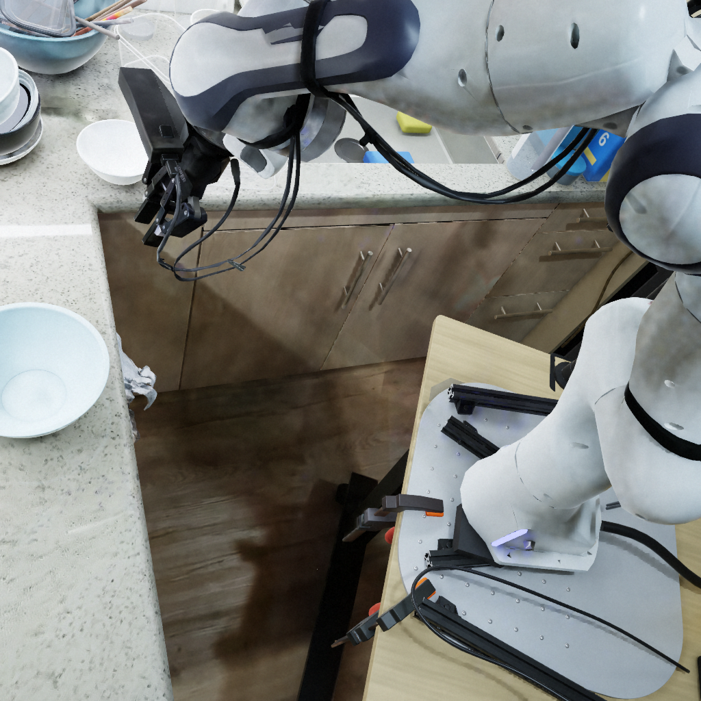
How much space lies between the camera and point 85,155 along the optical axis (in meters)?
1.01

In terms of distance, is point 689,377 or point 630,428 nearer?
point 689,377

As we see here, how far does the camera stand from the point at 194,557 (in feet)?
5.28

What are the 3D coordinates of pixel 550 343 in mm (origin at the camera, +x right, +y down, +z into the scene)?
(634, -23, 2019)

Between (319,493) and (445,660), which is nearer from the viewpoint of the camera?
(445,660)

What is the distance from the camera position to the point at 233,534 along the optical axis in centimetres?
166.5

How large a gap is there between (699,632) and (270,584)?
1.00 metres

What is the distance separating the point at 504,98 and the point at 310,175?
0.78m

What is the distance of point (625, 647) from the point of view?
3.060ft

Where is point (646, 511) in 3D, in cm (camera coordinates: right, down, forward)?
(28.8, 15.6, 61.9)

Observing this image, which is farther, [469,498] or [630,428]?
[469,498]

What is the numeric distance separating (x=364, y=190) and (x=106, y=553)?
2.570 feet

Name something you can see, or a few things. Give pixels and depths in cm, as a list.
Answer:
- drawer (563,264): 175.5 cm
- cabinet door (392,307): 167.4 cm

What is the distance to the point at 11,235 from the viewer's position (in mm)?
947

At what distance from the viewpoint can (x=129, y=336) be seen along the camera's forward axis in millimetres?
1427

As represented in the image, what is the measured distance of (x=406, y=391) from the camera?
205.9 cm

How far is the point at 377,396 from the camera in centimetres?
201.9

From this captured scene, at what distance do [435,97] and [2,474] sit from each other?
661 mm
